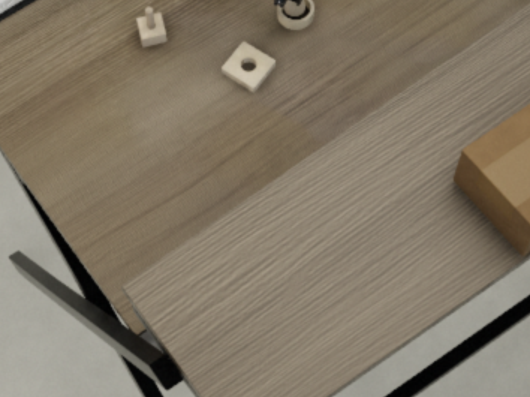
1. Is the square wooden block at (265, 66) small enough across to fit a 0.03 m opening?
No
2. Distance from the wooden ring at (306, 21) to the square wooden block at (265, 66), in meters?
0.07 m
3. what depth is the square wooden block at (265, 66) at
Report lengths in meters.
1.47 m
